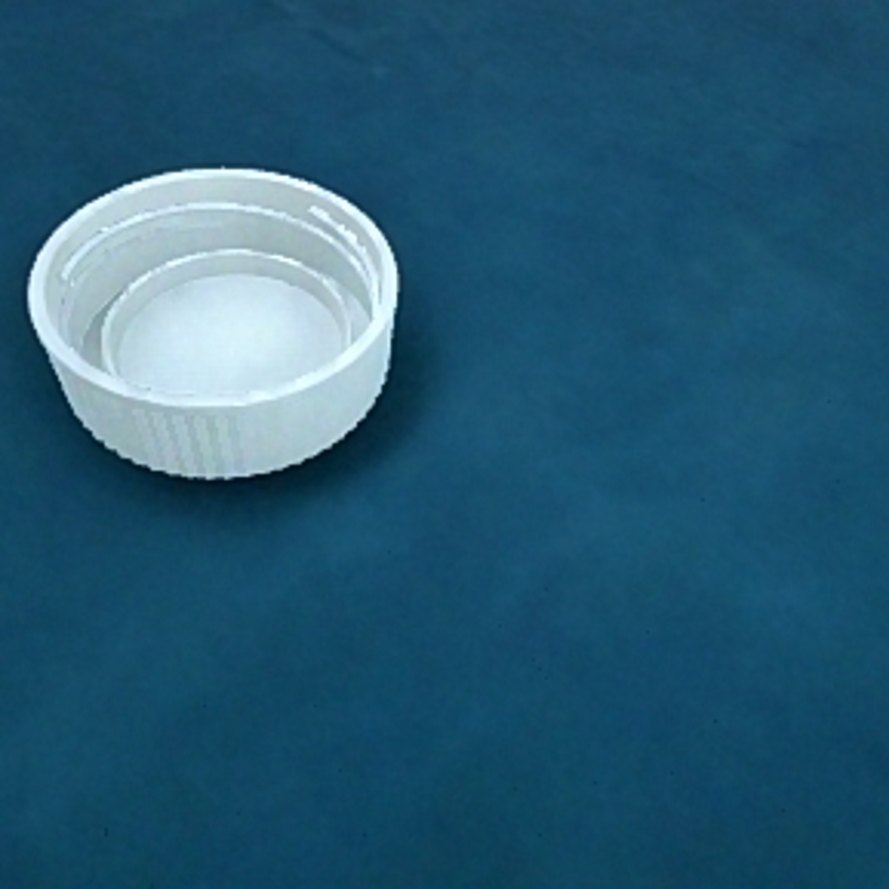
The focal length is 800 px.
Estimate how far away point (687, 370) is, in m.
0.086
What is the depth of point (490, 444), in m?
0.076
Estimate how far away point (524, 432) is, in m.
0.077
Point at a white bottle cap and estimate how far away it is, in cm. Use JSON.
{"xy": [201, 367], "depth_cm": 7.4}
